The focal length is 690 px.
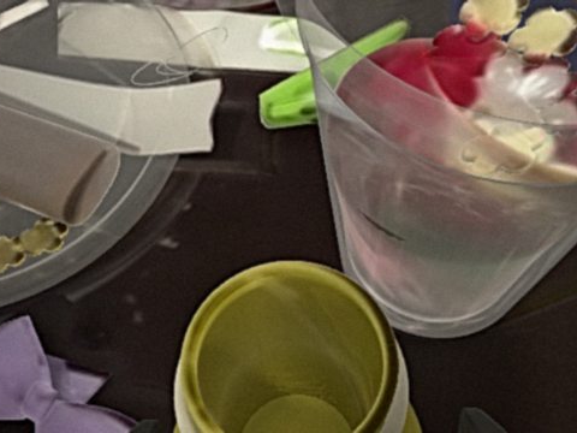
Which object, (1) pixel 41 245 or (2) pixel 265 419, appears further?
(1) pixel 41 245

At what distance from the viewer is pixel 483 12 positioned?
0.13 m

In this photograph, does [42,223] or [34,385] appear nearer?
[34,385]

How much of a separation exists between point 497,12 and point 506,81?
0.01m

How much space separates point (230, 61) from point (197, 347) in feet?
0.44

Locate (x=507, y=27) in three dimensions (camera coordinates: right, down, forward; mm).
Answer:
(42, -36, 130)

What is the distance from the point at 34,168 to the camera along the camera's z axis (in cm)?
17.1

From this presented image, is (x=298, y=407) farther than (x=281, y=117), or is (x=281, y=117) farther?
(x=281, y=117)

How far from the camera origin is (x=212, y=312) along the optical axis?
3.87 inches

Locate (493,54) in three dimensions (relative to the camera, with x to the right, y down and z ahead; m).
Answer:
(0.040, -0.031, 0.133)

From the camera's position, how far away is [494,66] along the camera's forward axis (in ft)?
0.43

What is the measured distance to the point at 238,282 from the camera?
0.328 ft

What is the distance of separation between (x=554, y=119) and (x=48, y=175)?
4.57 inches

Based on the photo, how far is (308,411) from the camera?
153 mm

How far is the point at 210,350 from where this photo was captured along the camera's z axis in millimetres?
105

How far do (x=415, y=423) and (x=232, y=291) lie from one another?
0.07m

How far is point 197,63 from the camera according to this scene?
8.42 inches

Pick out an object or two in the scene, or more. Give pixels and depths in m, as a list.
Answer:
- gold flower charm [10,251]: 0.173 m
- lilac small bow [53,402]: 0.156 m
- white ribbon [188,104]: 0.185 m
- lighter [45,177]: 0.169 m
